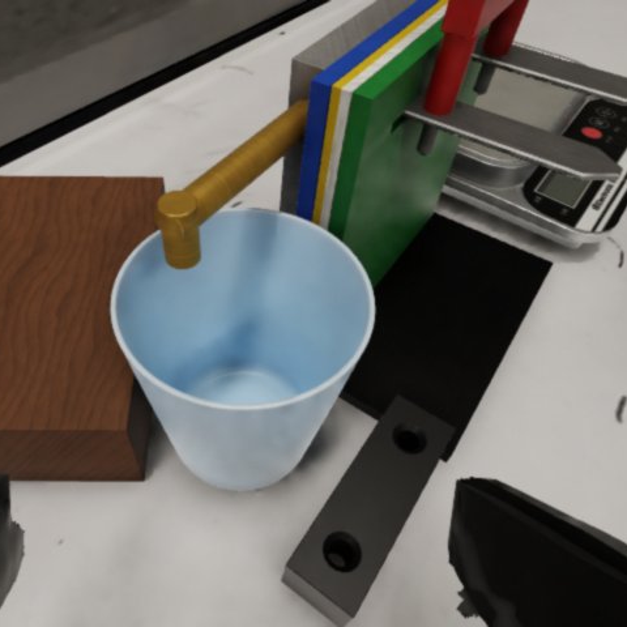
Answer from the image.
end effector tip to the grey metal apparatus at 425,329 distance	0.155 meters
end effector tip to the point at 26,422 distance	0.086 meters
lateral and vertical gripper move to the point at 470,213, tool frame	right: 0.137 meters, up: 0.068 meters
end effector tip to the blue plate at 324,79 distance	0.113 meters
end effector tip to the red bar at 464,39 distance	0.136 meters
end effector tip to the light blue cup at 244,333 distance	0.106 meters
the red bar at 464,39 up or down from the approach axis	up
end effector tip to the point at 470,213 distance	0.249 meters
